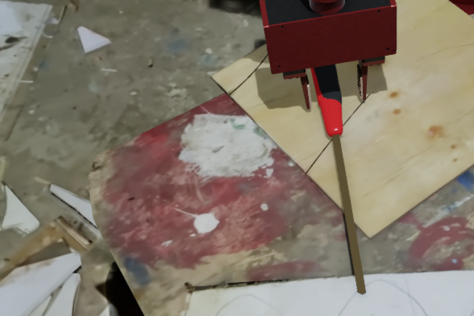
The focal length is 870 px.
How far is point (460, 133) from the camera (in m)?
1.008
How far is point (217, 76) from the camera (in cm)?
109.0
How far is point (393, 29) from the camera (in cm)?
93.5
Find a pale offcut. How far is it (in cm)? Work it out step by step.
Location: (29, 224)
Edge pixels: (2, 224), (23, 205)
Apparent span = sqrt((23 - 2)**2 + (224 - 205)**2) = 28 px
Real span ~ 4.9 cm
Distance from the camera = focal length * real span / apparent span = 870 * 4.9 / 28 = 152.2 cm
